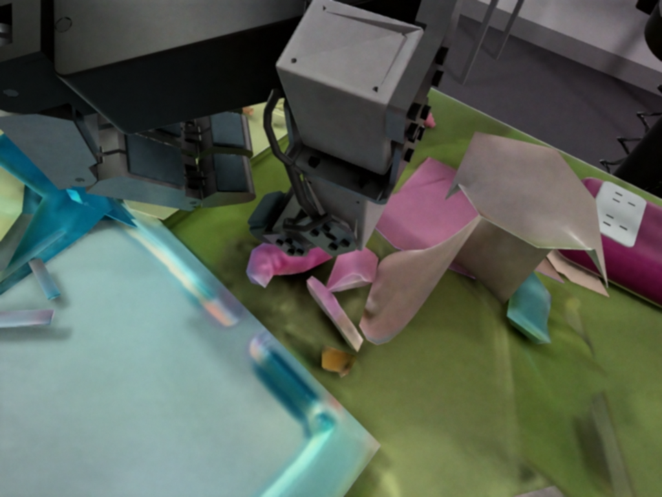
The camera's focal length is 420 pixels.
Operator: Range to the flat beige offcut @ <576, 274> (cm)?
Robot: 33.7
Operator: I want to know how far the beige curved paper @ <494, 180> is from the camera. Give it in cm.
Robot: 21.0
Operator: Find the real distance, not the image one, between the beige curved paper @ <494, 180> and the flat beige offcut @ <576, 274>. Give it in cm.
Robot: 17.9
